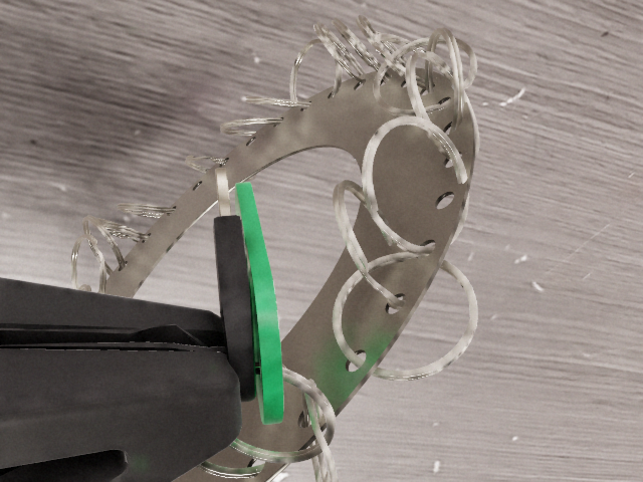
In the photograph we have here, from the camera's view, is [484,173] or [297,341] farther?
[484,173]

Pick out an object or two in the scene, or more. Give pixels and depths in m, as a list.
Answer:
- key [236, 283]: 0.093 m
- keyring [375, 114]: 0.177 m

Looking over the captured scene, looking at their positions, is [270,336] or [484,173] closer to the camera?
[270,336]

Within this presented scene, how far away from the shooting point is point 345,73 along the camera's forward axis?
0.274 metres

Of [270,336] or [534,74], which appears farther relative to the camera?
[534,74]

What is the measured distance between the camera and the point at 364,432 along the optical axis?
334mm

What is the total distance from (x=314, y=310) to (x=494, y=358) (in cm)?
22.8

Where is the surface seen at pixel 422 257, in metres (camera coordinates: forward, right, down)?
(0.125, 0.017, 0.003)

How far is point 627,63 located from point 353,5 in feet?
0.414

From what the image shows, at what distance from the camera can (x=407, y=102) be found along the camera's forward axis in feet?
0.556

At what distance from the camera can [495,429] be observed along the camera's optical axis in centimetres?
35.9

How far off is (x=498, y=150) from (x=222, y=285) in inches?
9.23

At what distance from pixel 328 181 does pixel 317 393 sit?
197 millimetres

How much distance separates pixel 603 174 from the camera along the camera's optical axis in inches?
12.89

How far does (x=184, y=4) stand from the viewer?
248mm

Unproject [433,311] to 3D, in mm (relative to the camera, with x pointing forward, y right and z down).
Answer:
(324, 49, 31)

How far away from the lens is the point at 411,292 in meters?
0.119

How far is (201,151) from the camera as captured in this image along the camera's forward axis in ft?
0.877
